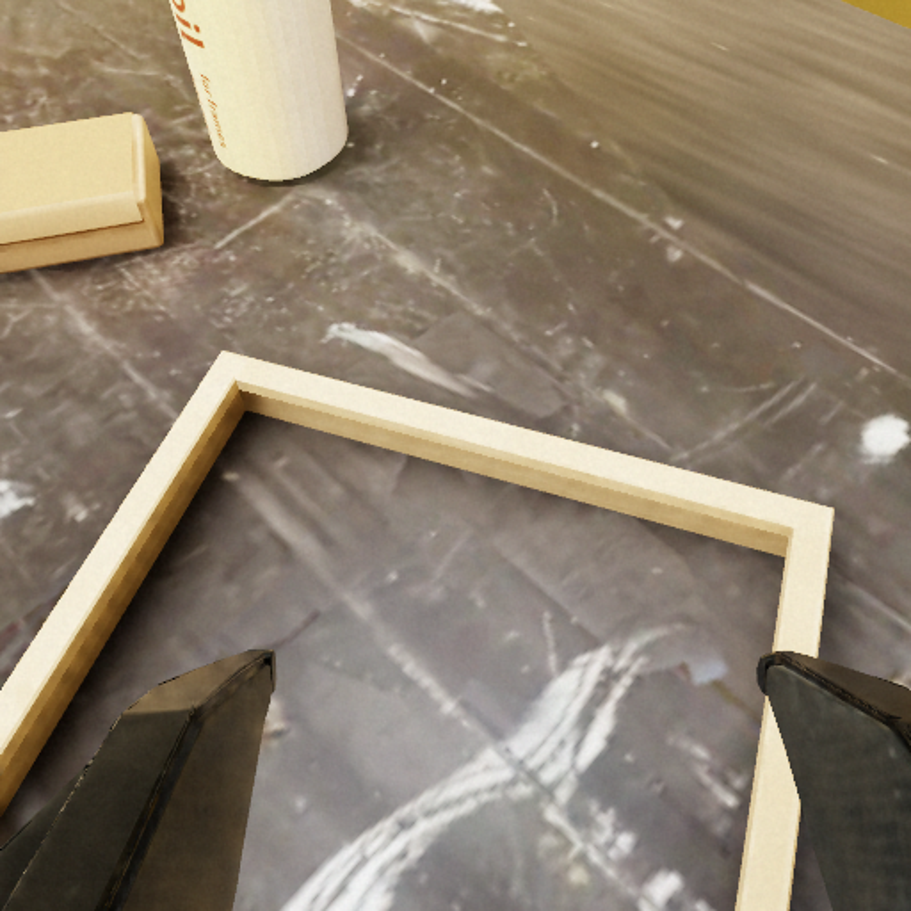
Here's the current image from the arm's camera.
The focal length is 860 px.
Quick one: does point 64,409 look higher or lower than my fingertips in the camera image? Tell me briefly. Point 64,409 is higher in the camera image.
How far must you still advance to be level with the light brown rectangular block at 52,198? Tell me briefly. Roughly 0.265 m.
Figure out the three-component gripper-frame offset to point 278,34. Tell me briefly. Approximately 0.078 m left, 0.096 m up and 0.281 m forward.
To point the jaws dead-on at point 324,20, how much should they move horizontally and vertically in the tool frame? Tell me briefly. Go 0.062 m left and 0.103 m up.
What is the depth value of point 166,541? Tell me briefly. It's about 0.287 m away.
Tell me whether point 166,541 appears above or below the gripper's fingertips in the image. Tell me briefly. In the image, point 166,541 is above the gripper's fingertips.
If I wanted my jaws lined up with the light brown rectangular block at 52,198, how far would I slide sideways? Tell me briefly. Something like 0.169 m left.
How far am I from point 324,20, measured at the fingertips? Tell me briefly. Around 0.322 m to point 324,20.
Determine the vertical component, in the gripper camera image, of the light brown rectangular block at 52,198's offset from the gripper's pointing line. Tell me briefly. Moving 0.036 m up aligns it.
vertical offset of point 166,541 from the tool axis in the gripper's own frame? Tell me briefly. Shift 0.067 m down.
